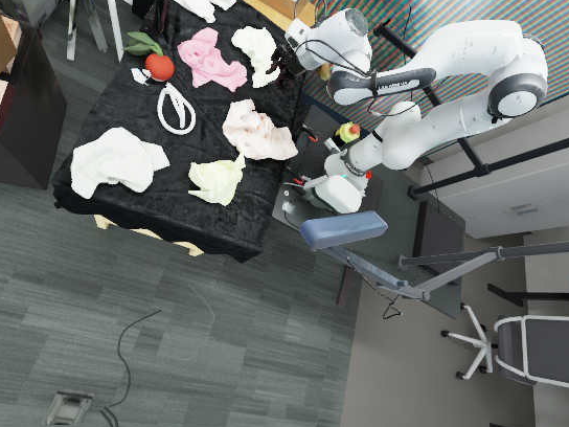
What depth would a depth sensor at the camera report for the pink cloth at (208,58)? ~101.3 cm
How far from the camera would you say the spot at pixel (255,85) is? ~107.5 cm
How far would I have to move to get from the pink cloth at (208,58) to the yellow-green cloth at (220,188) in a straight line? ~49.7 cm
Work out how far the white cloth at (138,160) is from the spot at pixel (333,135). ~86.5 cm
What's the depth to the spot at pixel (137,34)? ~84.5 cm
